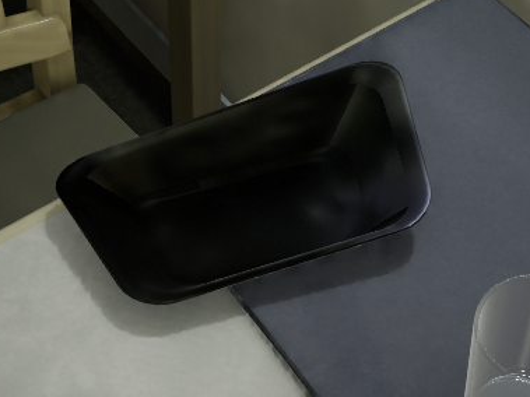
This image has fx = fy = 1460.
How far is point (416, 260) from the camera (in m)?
0.943
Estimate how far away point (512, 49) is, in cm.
107.0
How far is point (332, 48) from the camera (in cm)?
165.6
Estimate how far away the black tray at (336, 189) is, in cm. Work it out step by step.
True span: about 22.1 cm
Opposite edges: (91, 245), (416, 134)
Apparent span = sqrt((416 - 91)^2 + (245 - 134)^2) = 343 px
Depth = focal length * true span / apparent span = 1460 * 22.1 / 343 = 94.1 cm
